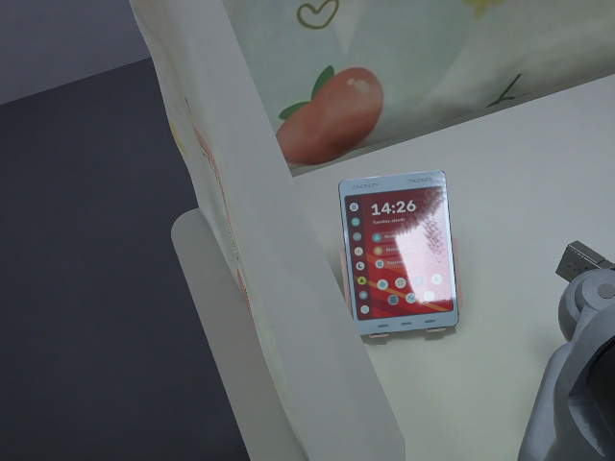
Input: The point at (560, 38) vs the point at (18, 240): is the first one farther from the camera?
a. Yes
b. No
Output: b
Input: what's the real distance the point at (560, 38) to the tablet stand @ (457, 263)
a. 0.6 m
b. 1.2 m
c. 0.8 m
d. 0.4 m
Output: d
Input: If you measured straight from the point at (17, 42) to the point at (355, 191) with a ruler, what would you get?
a. 1.4 m
b. 0.4 m
c. 0.8 m
Output: a
Input: How long would a straight line from the point at (18, 240) to the point at (74, 440) be?
a. 0.3 m
b. 0.5 m
Output: b
Input: Need depth of the tablet stand @ (457, 263) from the camera.
a. 1.6 m
b. 2.7 m
Output: a
Input: Which of the point at (564, 442) or the point at (355, 191) is the shorter distance from the camera?
a. the point at (564, 442)
b. the point at (355, 191)
Output: a
Input: Give the 3D distance separating the point at (156, 343) and the point at (564, 442).
a. 2.4 m
b. 1.6 m
Output: b
